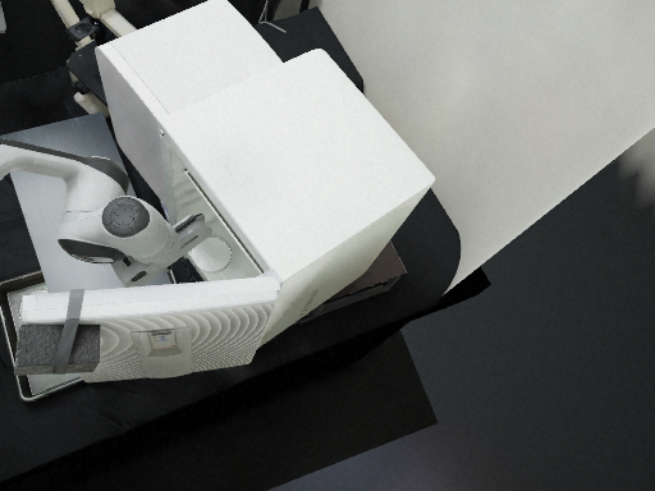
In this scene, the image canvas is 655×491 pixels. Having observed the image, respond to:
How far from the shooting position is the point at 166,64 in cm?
104.0

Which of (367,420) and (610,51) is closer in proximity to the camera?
(610,51)

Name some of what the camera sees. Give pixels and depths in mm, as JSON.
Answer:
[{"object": "white incubator", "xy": [269, 161], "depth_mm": 882}]

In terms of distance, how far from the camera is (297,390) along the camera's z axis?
82.41 inches

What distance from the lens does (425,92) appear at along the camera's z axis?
1.569 meters

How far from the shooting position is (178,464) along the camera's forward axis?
1902 mm

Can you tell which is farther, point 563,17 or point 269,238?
point 563,17

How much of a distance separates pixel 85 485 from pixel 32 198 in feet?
3.509

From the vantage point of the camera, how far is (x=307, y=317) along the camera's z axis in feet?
4.567

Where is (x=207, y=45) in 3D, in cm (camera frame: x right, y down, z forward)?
(-23.8, -39.8, 107.8)

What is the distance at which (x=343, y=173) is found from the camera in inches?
35.58

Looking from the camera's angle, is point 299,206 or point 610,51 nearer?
point 299,206

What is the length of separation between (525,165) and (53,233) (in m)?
1.124

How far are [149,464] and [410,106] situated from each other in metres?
1.488

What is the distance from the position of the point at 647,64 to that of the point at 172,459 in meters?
1.810

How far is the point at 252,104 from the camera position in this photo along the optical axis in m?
0.921

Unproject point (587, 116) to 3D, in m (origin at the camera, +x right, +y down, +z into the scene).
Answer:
(0.529, -0.261, 1.103)

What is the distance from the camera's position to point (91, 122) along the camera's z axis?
1388 millimetres
